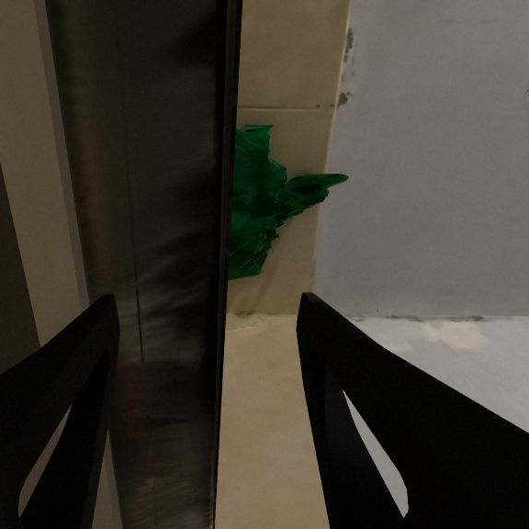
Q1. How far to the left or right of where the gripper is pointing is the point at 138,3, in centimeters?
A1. 1.6 centimeters left

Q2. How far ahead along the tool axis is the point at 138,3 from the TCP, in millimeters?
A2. 28 millimeters

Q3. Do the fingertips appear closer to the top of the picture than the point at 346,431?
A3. yes

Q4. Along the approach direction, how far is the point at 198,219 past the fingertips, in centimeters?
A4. 2.0 centimeters

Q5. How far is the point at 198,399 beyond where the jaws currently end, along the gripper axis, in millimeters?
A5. 10 millimeters

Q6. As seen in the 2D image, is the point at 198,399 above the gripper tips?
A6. no

